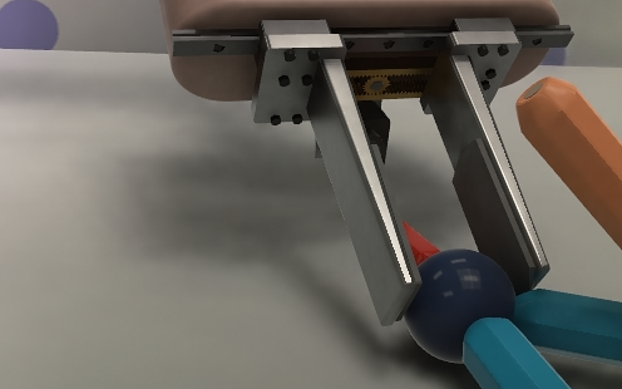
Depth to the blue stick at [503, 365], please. Approximately 19.2 centimeters.
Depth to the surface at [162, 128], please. Approximately 42.5 centimeters.
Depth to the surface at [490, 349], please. Approximately 19.8 centimeters.
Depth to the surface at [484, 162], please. Approximately 24.2 centimeters.
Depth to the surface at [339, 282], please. Approximately 27.5 centimeters.
